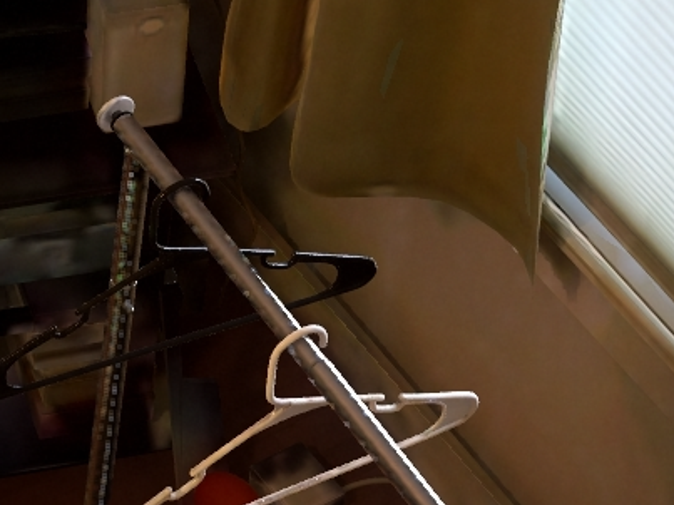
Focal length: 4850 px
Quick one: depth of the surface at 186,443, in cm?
About 615 centimeters.
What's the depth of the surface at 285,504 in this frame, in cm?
About 619 centimeters.
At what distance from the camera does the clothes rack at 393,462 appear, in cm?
About 417 centimeters.
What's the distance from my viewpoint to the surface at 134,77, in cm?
About 585 centimeters.
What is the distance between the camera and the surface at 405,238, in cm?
About 610 centimeters.
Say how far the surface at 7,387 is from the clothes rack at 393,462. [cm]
About 46 centimeters.
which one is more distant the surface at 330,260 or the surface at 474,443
The surface at 474,443.
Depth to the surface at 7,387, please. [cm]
About 447 centimeters.
